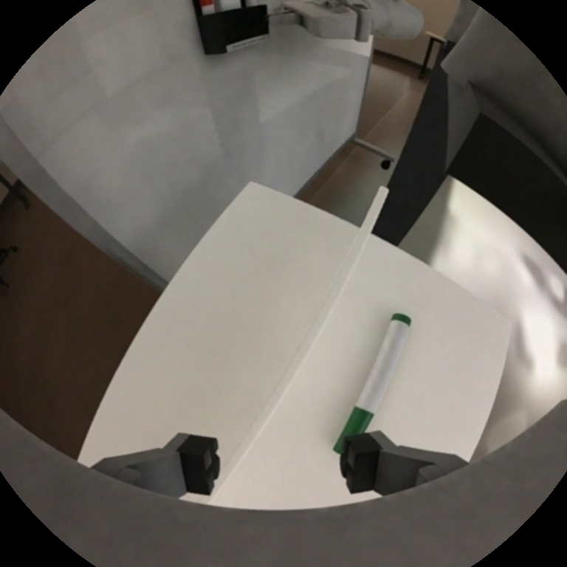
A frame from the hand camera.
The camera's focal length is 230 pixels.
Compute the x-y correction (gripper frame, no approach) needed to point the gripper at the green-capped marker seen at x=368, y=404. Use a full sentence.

The sideways and vertical offset from the gripper's axis to the green-capped marker seen at x=368, y=404 is 7.1 cm right and 1.6 cm down.

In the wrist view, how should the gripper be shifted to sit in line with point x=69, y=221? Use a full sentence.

The planar move that aligns the end effector with point x=69, y=221 is 29.7 cm left and 17.5 cm up.

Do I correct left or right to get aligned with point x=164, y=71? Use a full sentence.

Measured against the claw, point x=164, y=71 lies left.

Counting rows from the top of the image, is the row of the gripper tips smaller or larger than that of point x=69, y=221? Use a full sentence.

The row number is larger for the gripper tips.

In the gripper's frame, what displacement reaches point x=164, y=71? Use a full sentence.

The TCP reaches point x=164, y=71 after a tool-frame translation of 16.9 cm left, 38.6 cm up and 6.8 cm forward.

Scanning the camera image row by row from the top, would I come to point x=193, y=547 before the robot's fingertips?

No.

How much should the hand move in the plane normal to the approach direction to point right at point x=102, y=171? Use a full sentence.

The in-plane displacement from the gripper axis to point x=102, y=171 amounts to 25.2 cm left and 24.8 cm up.

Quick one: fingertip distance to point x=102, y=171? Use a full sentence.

Measured at the fingertips, my distance to point x=102, y=171 is 37.5 cm.

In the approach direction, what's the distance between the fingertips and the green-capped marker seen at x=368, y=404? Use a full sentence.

The fingertips would come level with the green-capped marker seen at x=368, y=404 after a forward move of 9.2 cm.

